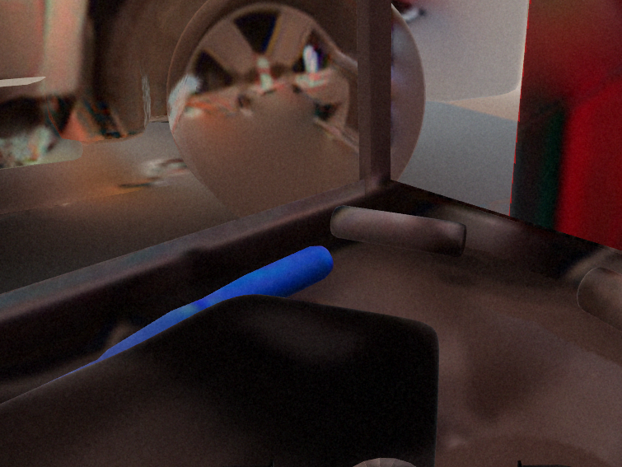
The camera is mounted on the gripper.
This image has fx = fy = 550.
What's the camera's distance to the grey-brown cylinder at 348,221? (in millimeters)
539 mm
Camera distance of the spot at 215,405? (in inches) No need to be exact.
8 in
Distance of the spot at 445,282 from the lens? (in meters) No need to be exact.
0.47 m
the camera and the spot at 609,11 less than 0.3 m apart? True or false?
false
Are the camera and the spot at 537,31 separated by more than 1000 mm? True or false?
false
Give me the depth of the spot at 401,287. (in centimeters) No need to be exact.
47 cm
